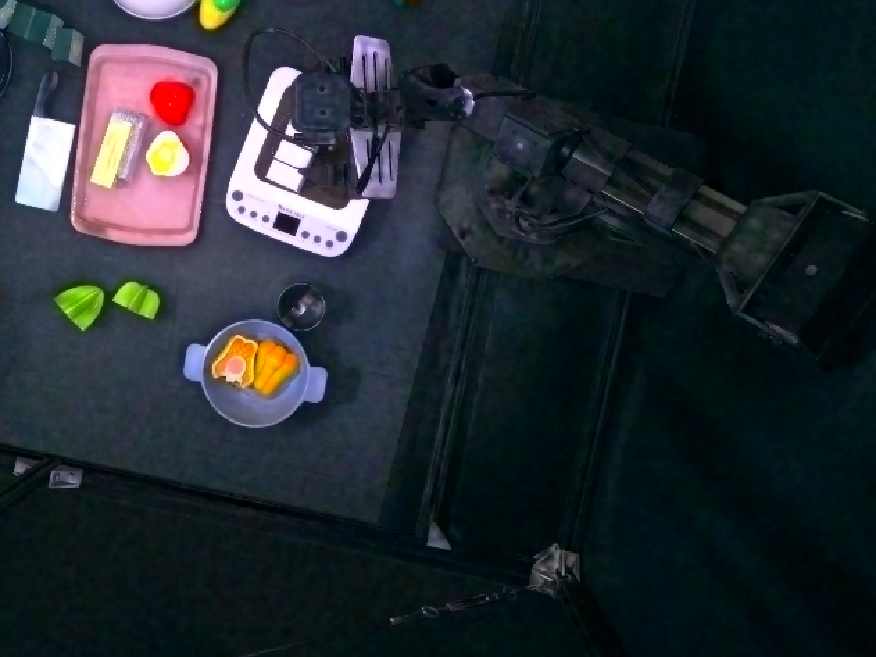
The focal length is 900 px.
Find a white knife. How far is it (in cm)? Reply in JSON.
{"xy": [46, 190], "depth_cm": 104.1}
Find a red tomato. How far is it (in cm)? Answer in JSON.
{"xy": [168, 97], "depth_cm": 100.8}
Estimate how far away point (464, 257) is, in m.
1.03
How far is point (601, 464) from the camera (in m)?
1.02
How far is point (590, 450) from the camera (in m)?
1.02
